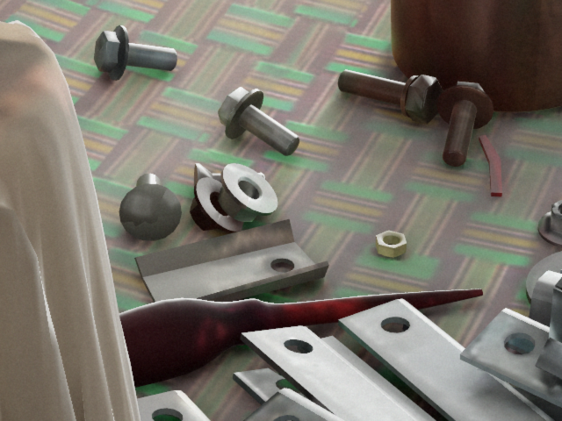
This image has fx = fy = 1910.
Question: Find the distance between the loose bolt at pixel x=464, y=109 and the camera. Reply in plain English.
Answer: Its depth is about 82.5 centimeters.

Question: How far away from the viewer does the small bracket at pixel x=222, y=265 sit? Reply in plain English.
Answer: The depth is 74.6 centimeters.

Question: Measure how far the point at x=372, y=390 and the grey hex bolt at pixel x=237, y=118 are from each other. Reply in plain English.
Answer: Estimated: 19.8 centimeters.

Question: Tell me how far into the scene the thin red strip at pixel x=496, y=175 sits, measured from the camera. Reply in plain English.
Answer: It's about 80.5 centimeters away.

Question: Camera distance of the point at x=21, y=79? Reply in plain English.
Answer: It's 51.4 centimeters away.

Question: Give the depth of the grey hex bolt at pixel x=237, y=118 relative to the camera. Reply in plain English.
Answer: About 82.1 centimeters from the camera.

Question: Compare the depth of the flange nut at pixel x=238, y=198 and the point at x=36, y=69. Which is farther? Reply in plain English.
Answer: The flange nut at pixel x=238, y=198 lies farther out.

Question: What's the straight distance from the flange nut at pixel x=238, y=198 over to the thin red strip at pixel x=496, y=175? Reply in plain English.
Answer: ~11.6 centimeters

